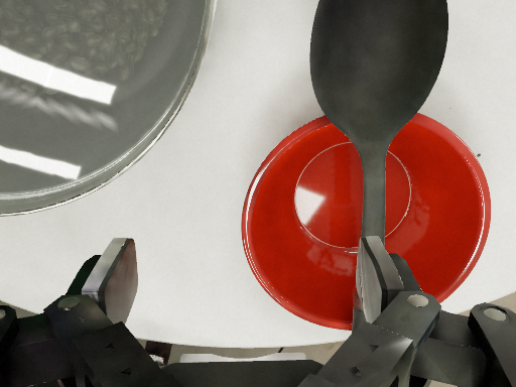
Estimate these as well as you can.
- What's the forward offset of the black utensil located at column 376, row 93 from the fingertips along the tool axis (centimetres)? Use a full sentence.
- The axial distance from the jaws to the black utensil located at column 376, row 93 is 14.3 cm.
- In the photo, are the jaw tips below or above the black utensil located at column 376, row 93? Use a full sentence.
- In the photo, the jaw tips are below the black utensil located at column 376, row 93.
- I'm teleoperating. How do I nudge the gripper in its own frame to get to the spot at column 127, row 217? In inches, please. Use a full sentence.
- Measured from the fingertips in the gripper's frame, the spot at column 127, row 217 lies 3.8 in left, 3.3 in down and 7.9 in forward.
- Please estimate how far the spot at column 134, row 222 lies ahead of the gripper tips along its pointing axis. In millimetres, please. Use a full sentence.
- The approach depth from the fingertips to the spot at column 134, row 222 is about 199 mm.
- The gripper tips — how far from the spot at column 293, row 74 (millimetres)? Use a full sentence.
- The distance from the fingertips to the spot at column 293, row 74 is 203 mm.
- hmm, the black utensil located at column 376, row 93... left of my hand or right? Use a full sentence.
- The black utensil located at column 376, row 93 lies to the gripper's right.
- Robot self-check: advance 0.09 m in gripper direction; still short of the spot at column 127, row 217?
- Yes
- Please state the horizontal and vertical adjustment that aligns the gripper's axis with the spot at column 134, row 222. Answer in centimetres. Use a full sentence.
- To center the spot at column 134, row 222 on the tool axis, the gripper moves 9.1 cm left and 8.8 cm down.
